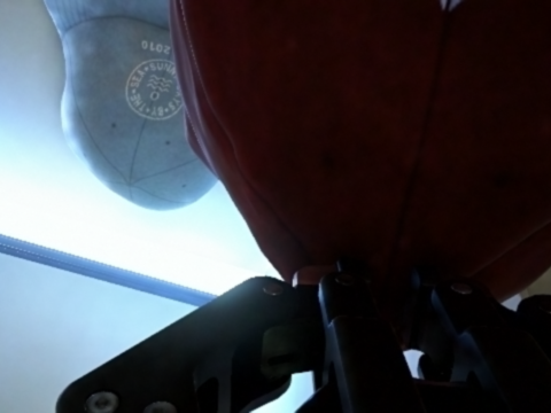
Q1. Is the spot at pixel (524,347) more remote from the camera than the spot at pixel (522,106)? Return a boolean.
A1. false

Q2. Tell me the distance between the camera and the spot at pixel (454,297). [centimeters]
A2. approximately 11.7 centimetres

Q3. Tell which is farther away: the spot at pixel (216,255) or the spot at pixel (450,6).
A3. the spot at pixel (216,255)

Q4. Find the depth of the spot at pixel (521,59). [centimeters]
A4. approximately 11.6 centimetres

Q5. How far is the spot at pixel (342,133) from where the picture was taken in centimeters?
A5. approximately 12.3 centimetres

